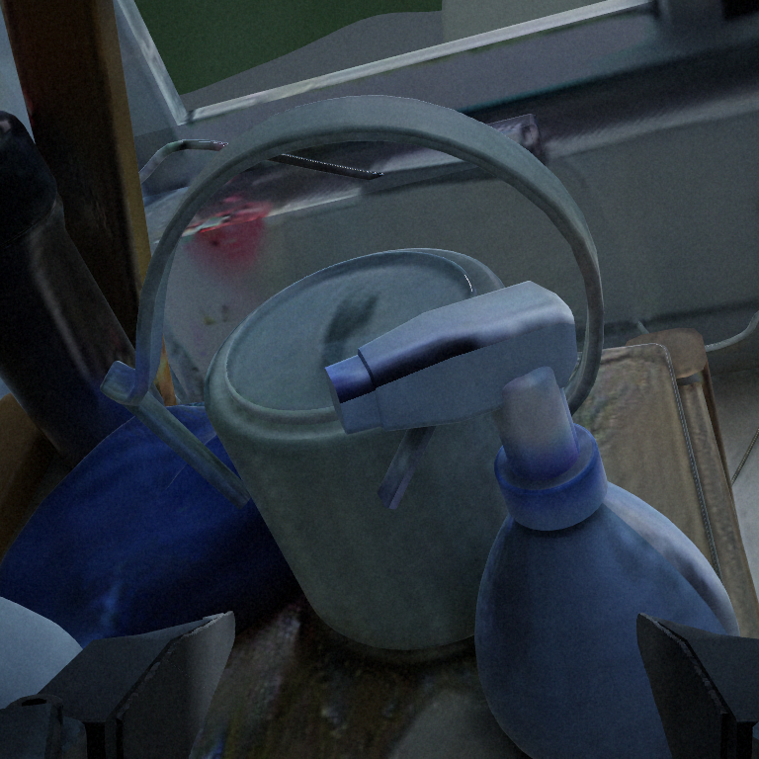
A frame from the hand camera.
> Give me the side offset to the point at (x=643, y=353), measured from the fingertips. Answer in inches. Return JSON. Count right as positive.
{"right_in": 3.8}
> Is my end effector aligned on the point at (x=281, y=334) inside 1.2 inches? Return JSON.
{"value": false}
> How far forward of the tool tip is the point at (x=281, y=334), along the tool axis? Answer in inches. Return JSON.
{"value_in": 9.2}
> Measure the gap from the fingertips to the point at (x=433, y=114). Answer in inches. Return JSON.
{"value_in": 8.2}
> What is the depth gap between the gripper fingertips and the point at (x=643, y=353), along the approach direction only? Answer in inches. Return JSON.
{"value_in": 14.0}
